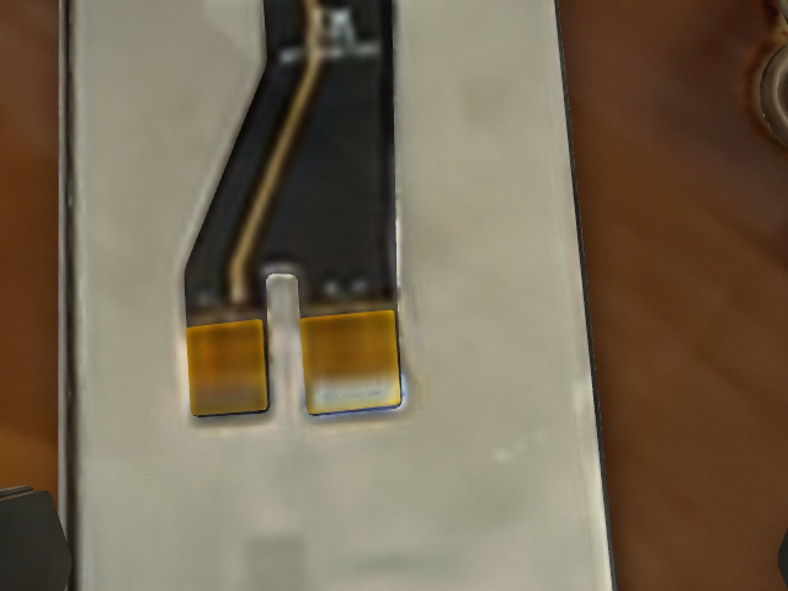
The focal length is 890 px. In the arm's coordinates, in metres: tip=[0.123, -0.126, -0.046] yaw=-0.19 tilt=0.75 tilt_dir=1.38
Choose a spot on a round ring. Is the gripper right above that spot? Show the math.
Round ring: pixel (778, 121)
Spot straight below the gripper: (416, 461)
Offset right in the image ≈ 0.051 m
Offset up in the image ≈ 0.047 m
Image right, in the arm's axes = (cos(yaw), sin(yaw)) = (cos(-0.19), sin(-0.19)) = (0.982, -0.189)
Image up, in the arm's axes = (-sin(yaw), cos(yaw)) = (0.189, 0.982)
Move = offset right × image right + offset up × image up = 0.051 × (0.982, -0.189) + 0.047 × (0.189, 0.982) = (0.059, 0.037) m
Goal = tip + move = (0.123, -0.126) + (0.059, 0.037) = (0.182, -0.089) m
Length of the move = √(0.059² + 0.037²) = 0.070 m
Lined up (within 0.02 m)? 0.070 ≥ 0.02, so no
